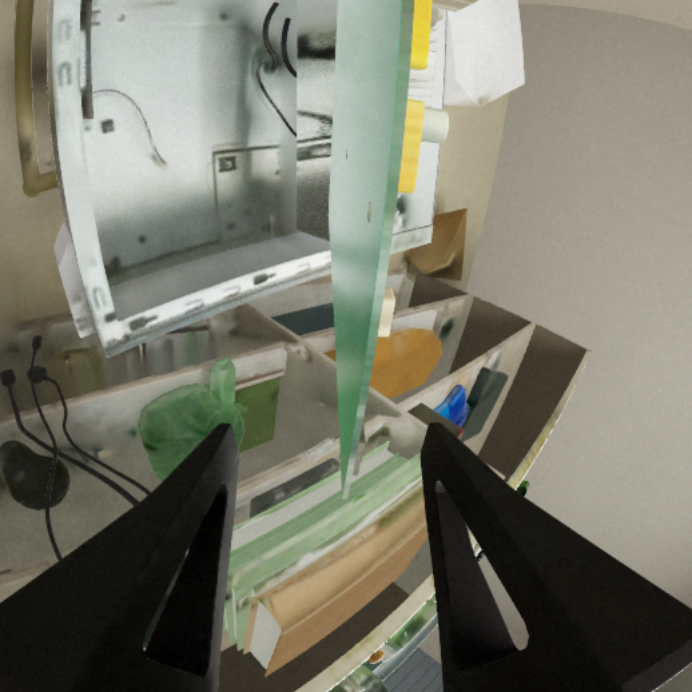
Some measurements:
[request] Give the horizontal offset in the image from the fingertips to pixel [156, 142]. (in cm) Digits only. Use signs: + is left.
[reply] +14.5
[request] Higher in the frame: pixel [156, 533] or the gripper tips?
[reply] the gripper tips
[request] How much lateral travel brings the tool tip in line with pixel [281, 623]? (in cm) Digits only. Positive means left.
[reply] +3.9
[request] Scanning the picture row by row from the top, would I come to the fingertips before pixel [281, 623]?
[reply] yes
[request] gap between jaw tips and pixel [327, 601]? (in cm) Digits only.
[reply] 31.7
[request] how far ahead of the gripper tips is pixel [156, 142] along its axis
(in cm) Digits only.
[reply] 25.4
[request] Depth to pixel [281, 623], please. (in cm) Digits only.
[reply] 26.6
